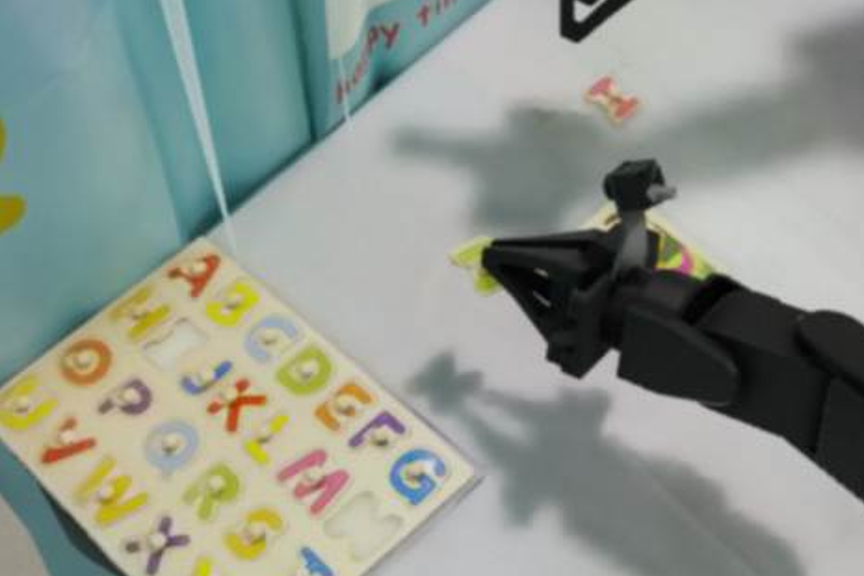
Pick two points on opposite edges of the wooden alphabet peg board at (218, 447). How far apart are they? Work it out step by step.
Actual span: about 21.8 cm
Opposite edges: (106, 553), (330, 343)
Span in the image = sqrt((330 - 106)^2 + (553 - 343)^2) = 307 px
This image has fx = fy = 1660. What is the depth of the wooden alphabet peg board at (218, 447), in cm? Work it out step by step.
Depth = focal length * actual span / span in the image = 1660 * 21.8 / 307 = 117.9 cm
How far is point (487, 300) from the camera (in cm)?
123.3
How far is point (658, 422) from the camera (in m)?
1.166
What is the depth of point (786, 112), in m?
1.309
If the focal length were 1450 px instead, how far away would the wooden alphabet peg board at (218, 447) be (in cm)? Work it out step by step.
Depth = focal length * actual span / span in the image = 1450 * 21.8 / 307 = 103.0 cm
